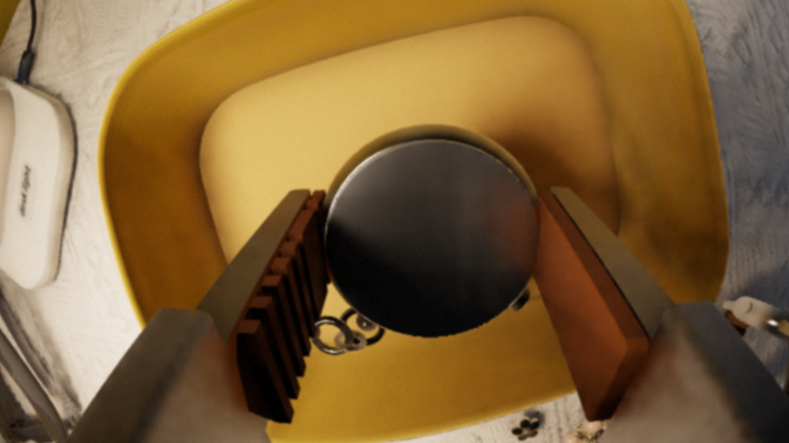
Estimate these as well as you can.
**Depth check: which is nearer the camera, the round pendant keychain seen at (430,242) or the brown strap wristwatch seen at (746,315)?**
That's the round pendant keychain.

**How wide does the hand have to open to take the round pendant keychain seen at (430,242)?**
Somewhere near 3.6 centimeters.

